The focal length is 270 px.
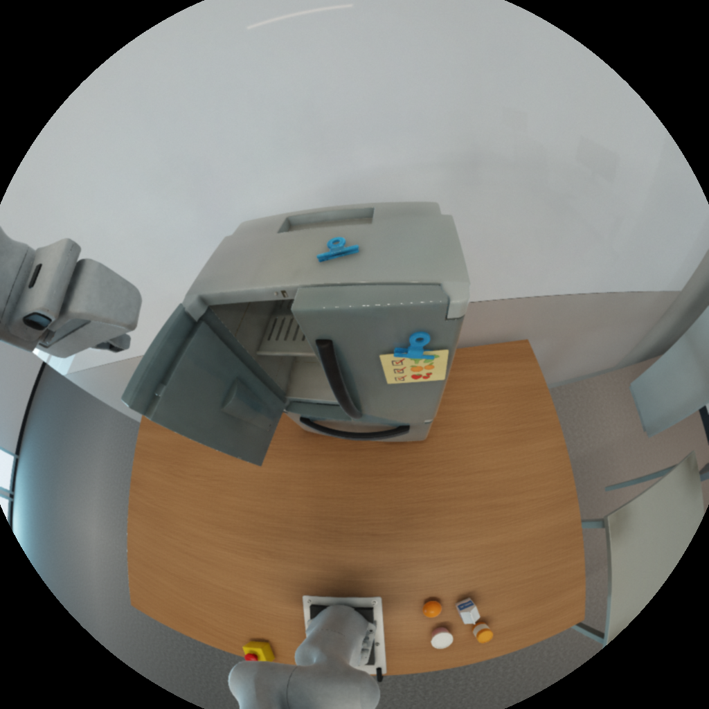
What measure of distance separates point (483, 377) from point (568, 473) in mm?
432

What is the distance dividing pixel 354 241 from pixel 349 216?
0.326 ft

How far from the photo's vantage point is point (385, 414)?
1.685 feet

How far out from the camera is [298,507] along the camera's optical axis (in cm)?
66.9

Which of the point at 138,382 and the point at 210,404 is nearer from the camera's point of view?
the point at 138,382

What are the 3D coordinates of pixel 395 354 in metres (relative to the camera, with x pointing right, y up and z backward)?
(0.048, 0.000, -0.308)

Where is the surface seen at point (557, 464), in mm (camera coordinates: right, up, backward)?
(612, -332, -590)

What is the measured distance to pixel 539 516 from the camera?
52.5cm

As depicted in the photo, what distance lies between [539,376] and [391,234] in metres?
0.760

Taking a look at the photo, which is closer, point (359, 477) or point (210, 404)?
point (210, 404)

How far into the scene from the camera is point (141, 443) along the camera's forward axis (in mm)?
850

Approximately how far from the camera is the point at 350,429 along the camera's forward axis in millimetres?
652

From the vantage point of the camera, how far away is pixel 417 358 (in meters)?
0.311

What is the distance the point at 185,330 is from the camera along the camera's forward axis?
319 millimetres

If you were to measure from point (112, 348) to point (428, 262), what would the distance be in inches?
15.04

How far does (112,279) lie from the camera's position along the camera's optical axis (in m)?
0.147
